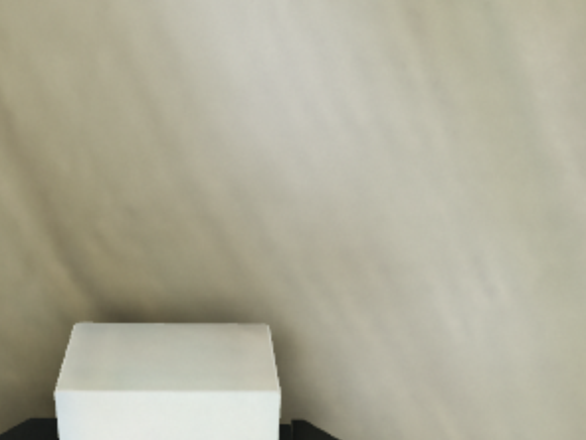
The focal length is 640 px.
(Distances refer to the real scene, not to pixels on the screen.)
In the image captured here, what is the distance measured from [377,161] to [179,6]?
0.034 m

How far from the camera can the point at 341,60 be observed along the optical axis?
0.276ft

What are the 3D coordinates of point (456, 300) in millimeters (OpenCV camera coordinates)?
(24, 12, 104)

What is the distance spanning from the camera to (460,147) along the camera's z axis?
92 millimetres

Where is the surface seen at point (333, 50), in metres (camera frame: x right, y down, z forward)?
(0.005, -0.022, 0.083)

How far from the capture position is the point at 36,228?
89 mm

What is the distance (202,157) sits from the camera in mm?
87

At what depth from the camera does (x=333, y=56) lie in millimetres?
84

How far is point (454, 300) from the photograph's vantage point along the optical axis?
10.4cm

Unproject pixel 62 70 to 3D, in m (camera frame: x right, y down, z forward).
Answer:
(-0.030, -0.019, 0.079)

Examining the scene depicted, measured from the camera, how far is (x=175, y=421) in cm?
8.6

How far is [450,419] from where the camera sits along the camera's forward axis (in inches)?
4.52

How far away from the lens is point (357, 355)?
106 millimetres
